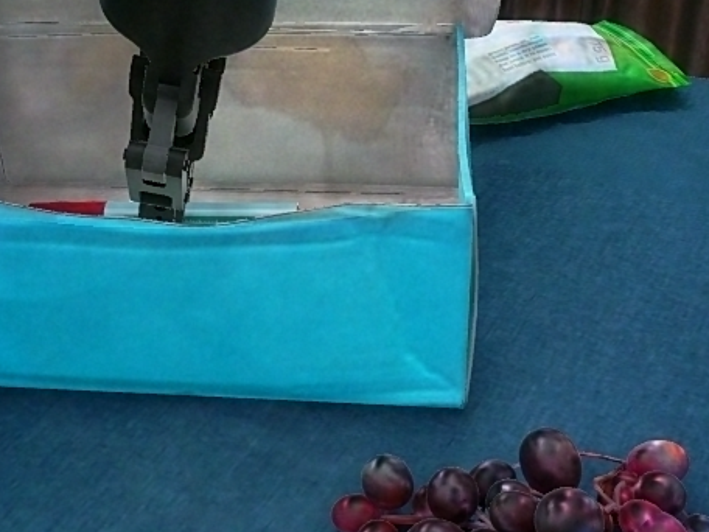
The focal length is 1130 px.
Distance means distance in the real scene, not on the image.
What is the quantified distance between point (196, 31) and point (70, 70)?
211 millimetres

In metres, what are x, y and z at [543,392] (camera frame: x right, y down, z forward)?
(0.084, 0.056, 0.505)

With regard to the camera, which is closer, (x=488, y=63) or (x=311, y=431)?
(x=311, y=431)

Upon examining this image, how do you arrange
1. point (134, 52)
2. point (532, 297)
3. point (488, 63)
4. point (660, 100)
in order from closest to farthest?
point (532, 297)
point (134, 52)
point (488, 63)
point (660, 100)

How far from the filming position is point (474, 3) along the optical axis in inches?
23.06

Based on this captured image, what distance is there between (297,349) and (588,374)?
0.135 meters

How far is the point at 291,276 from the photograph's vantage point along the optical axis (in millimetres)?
458

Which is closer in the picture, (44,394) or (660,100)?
(44,394)

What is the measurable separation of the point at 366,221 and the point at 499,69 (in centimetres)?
29.4

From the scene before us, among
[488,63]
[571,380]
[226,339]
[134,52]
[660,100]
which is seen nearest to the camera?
[226,339]

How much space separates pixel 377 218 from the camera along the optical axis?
442 millimetres

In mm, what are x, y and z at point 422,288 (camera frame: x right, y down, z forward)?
(27, 9, 461)

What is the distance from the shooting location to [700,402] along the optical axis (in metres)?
0.499

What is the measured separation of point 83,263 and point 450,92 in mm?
250

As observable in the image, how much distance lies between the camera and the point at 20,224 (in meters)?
0.455

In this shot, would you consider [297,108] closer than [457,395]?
No

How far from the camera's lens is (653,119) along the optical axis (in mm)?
734

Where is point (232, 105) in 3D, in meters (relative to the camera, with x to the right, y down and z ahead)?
(-0.069, -0.091, 0.638)

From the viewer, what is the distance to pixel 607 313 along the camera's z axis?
1.823 ft

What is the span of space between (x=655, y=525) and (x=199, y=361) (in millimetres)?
205

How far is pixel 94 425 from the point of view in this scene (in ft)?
1.601

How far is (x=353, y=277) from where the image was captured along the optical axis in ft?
1.503

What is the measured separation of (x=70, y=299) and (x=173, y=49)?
0.115 meters
